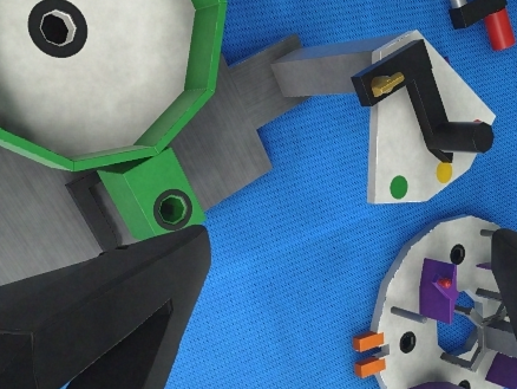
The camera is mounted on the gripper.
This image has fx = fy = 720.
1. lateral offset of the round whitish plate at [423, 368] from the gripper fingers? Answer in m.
In the left-right direction, the round whitish plate at [423, 368] is displaced from the claw by 0.052m to the right.
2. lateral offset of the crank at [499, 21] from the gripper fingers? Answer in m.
In the left-right direction, the crank at [499, 21] is displaced from the claw by 0.098m to the right.
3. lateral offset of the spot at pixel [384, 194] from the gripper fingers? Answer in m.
In the left-right direction, the spot at pixel [384, 194] is displaced from the claw by 0.015m to the right.
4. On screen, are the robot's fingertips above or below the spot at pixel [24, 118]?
In the image, the robot's fingertips are below the spot at pixel [24, 118].
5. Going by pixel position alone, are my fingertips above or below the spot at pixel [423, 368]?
The fingertips appear above the spot at pixel [423, 368] in the shot.
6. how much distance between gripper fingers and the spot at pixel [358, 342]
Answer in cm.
The distance separating the spot at pixel [358, 342] from the fingertips is 29.9cm.
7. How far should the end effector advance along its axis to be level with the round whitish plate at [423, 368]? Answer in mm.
In the gripper's forward direction, the gap from the tips to the round whitish plate at [423, 368] measures 222mm.
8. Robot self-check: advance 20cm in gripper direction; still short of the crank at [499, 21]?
yes
